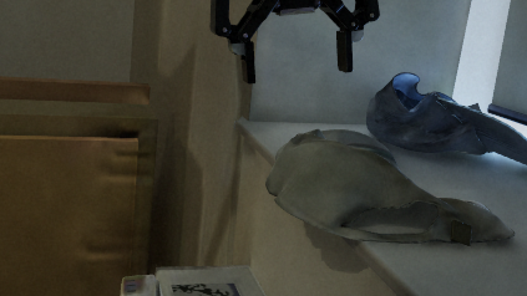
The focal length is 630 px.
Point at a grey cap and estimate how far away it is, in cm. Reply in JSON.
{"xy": [359, 171], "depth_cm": 51.7}
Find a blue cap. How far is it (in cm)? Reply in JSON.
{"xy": [390, 107], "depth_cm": 74.7}
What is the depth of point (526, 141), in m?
0.68
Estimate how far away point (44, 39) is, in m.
2.41
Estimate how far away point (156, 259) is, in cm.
161.0
